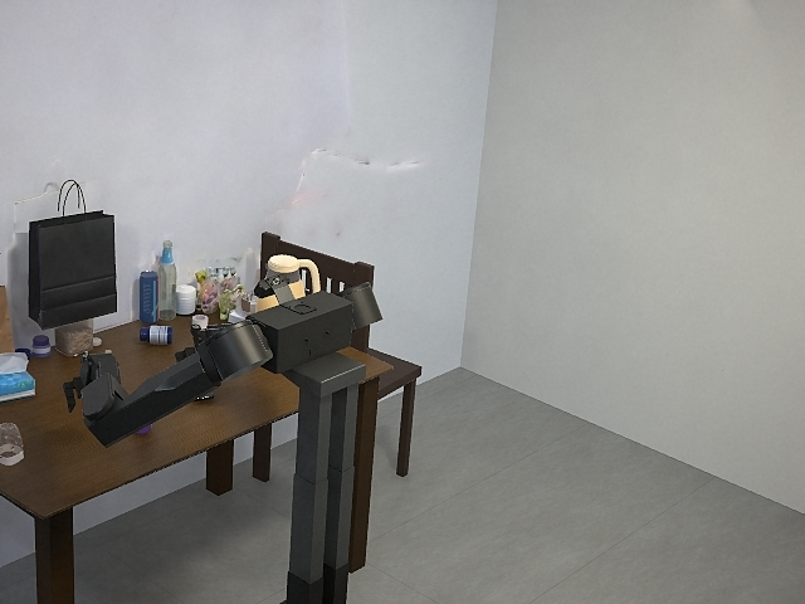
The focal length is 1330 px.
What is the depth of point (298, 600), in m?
3.39
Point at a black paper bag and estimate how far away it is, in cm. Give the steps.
Pixel: (62, 254)
Edge pixels: (29, 255), (115, 255)
Size in the image = 115 − 29 = 86 px
True size ≈ 25.5 cm
Distance from the camera = focal length × true size ÷ size in the image = 1330 × 25.5 ÷ 86 = 394.4 cm
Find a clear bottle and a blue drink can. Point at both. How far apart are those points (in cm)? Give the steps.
Clear bottle: at (167, 283), depth ≈ 437.0 cm
Blue drink can: at (149, 307), depth ≈ 435.8 cm
Difference in the image plane ≈ 9.9 cm
Depth difference = 437.0 − 435.8 = 1.2 cm
Total distance = √(difference in the image plane² + depth difference²) = √(9.9² + 1.2²) = 10.0 cm
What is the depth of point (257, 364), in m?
3.09
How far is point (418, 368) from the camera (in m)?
4.89
